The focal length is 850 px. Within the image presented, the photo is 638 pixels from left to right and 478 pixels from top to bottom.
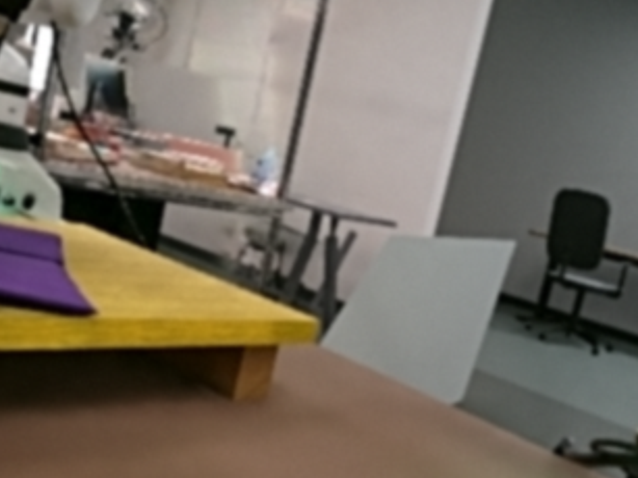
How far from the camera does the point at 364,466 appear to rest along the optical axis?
1.979 ft

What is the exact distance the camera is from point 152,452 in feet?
1.751

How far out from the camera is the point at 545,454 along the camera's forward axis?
29.33 inches

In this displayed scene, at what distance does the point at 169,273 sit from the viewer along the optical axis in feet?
2.476

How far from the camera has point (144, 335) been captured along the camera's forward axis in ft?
1.853

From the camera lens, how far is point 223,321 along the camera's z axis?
618 millimetres

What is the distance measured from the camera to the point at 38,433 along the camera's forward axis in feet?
1.699

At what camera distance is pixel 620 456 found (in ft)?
2.023

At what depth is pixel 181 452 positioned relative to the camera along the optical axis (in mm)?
546
